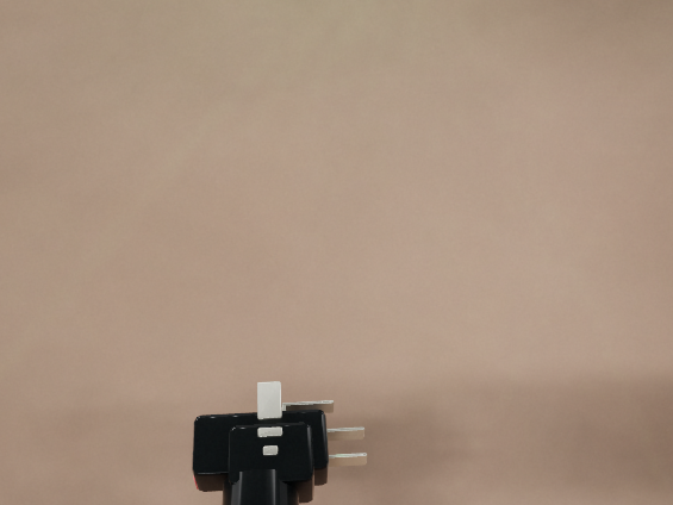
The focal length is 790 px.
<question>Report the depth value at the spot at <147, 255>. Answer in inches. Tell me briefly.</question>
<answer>From the viewpoint of this photo, the spot at <147, 255> is 9.8 in away.</answer>
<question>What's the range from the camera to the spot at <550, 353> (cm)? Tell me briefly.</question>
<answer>The distance from the camera to the spot at <550, 353> is 23.4 cm.</answer>
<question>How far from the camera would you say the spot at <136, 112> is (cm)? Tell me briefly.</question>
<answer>The spot at <136, 112> sits 27.7 cm from the camera.</answer>
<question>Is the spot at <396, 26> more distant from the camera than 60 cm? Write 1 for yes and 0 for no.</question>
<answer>0</answer>
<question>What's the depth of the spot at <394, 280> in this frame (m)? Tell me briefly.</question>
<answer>From the lens, the spot at <394, 280> is about 0.245 m away.</answer>
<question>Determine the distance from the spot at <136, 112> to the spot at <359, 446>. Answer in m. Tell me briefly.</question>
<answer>Measured in 3D, the distance from the spot at <136, 112> to the spot at <359, 446> is 0.140 m.</answer>
